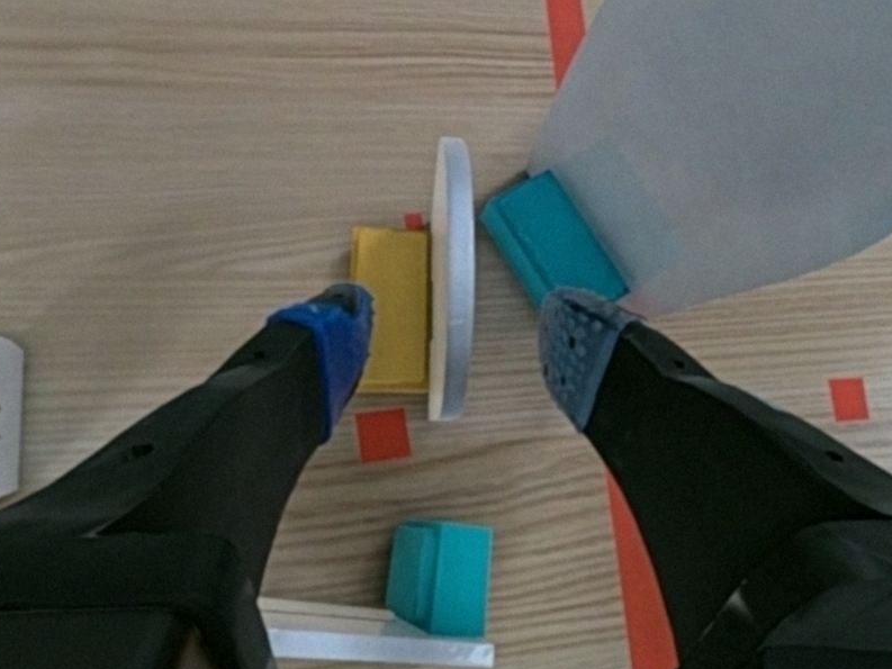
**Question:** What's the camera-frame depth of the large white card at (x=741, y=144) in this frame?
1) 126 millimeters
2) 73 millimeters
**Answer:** 1

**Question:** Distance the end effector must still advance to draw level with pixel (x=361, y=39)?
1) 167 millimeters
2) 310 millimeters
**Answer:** 1

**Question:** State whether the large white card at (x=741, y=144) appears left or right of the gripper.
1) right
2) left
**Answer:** 1

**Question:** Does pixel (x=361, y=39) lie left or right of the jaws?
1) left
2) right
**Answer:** 1

